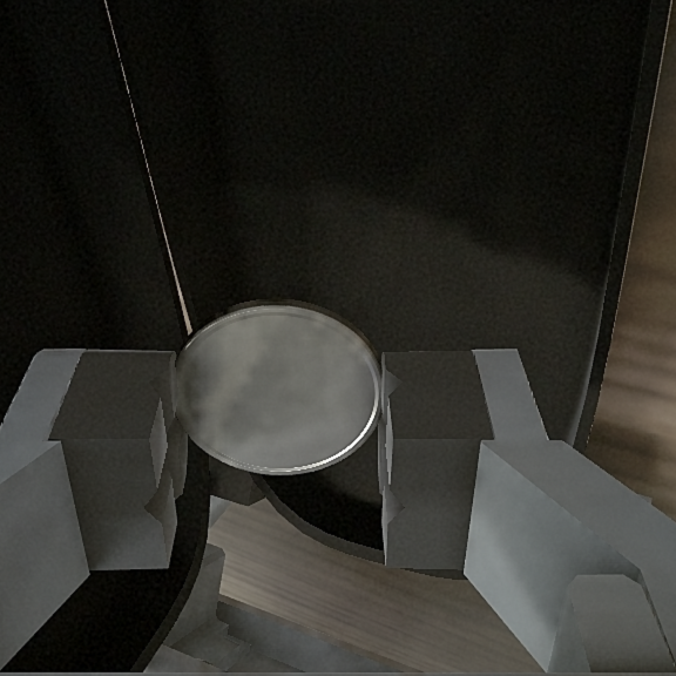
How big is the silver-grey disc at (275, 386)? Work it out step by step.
Real size ≈ 2.3 cm
Edge pixels: (177, 386), (381, 386)
Size in pixels = 381 − 177 = 204 px
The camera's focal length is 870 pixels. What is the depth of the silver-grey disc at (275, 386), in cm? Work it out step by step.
Distance = focal length × real size / size in pixels = 870 × 2.3 / 204 = 9.8 cm
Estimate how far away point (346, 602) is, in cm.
22.3
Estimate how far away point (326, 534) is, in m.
0.152
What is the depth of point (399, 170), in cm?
11.6
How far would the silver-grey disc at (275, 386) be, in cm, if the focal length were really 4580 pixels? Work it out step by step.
Distance = focal length × real size / size in pixels = 4580 × 2.3 / 204 = 51.6 cm
